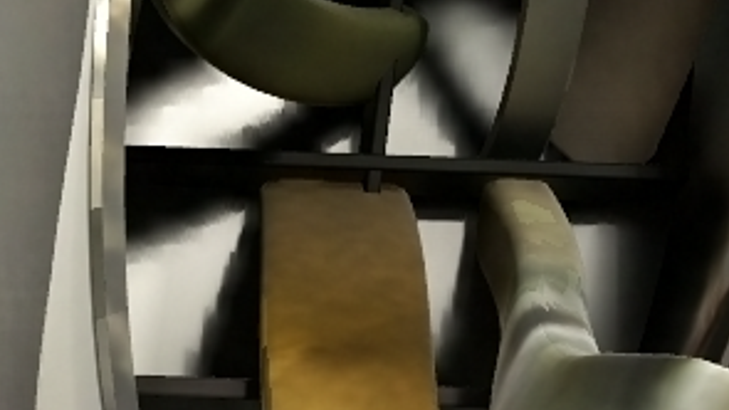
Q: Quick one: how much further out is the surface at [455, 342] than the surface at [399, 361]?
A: Approximately 10.7 centimeters
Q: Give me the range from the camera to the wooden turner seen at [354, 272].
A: Approximately 71.7 centimeters
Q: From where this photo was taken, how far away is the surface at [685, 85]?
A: Approximately 79.3 centimeters
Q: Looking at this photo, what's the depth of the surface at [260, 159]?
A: Approximately 77.0 centimeters
